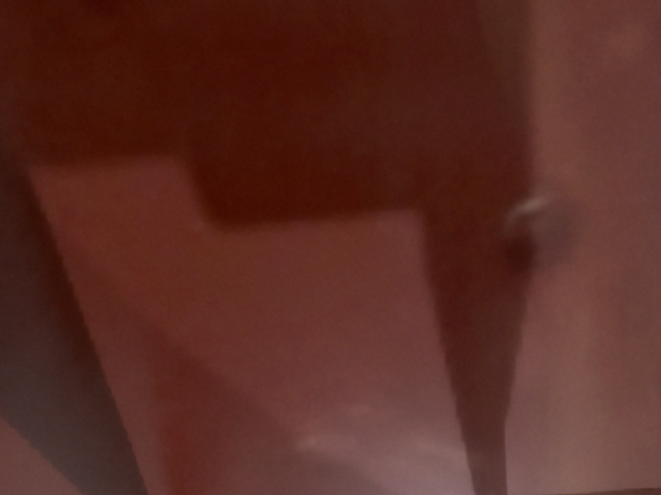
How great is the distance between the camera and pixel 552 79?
123mm

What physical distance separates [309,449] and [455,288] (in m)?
0.047

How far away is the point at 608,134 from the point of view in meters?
0.126

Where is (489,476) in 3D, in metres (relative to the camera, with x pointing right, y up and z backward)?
(0.035, -0.050, -0.147)

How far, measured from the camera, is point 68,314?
5.14 inches

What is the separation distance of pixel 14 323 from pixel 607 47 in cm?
12.5

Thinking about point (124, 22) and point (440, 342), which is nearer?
point (124, 22)

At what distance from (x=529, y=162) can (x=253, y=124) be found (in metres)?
0.053

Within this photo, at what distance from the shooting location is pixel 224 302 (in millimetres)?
132

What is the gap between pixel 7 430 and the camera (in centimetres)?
13.7

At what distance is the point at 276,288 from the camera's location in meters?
0.131

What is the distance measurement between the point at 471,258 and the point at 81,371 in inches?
3.23

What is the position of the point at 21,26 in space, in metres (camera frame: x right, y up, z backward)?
(-0.054, 0.039, -0.115)

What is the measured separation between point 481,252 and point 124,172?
7.0 cm

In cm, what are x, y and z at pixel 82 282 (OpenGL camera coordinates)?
(-4.9, -0.7, -12.9)

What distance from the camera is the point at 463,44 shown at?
0.120 meters

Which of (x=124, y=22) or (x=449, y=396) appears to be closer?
(x=124, y=22)

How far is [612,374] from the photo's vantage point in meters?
0.141

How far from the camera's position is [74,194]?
124 millimetres

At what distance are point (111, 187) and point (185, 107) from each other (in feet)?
0.068
